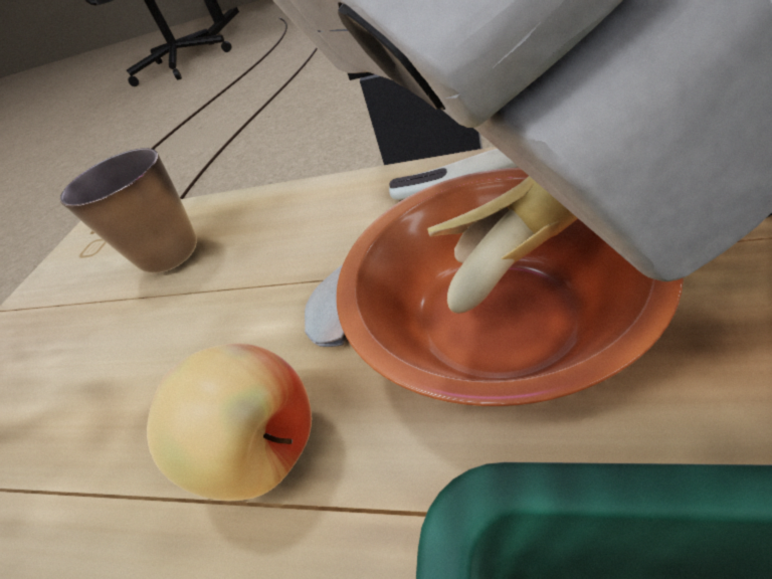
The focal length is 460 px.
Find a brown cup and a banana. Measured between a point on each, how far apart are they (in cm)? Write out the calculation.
Brown cup: at (149, 209), depth ≈ 33.9 cm
Banana: at (541, 218), depth ≈ 21.6 cm
Offset in the image plane ≈ 24.9 cm
Depth offset = 33.9 - 21.6 = 12.3 cm
Straight-line distance = √(offset in the image plane² + depth offset²) = √(24.9² + 12.3²) = 27.8 cm
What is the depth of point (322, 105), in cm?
178.5
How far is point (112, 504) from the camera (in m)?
0.243
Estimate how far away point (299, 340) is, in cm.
29.2
